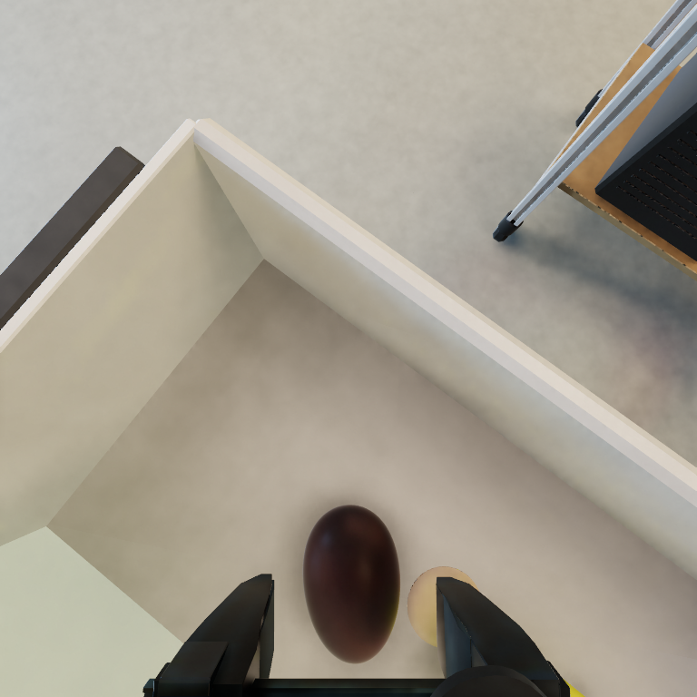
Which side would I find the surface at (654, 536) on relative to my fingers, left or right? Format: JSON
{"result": "right"}
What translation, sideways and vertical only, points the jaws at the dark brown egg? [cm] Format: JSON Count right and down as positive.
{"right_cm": 0.4, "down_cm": -1.0}
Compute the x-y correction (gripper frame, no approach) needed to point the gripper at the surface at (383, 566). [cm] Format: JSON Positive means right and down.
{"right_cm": 1.0, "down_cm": -1.0}
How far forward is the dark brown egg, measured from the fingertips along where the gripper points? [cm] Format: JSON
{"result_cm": 0.7}
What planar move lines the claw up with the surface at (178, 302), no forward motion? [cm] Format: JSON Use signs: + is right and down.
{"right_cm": -6.9, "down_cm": -10.9}
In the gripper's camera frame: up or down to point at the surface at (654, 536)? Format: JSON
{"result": "up"}
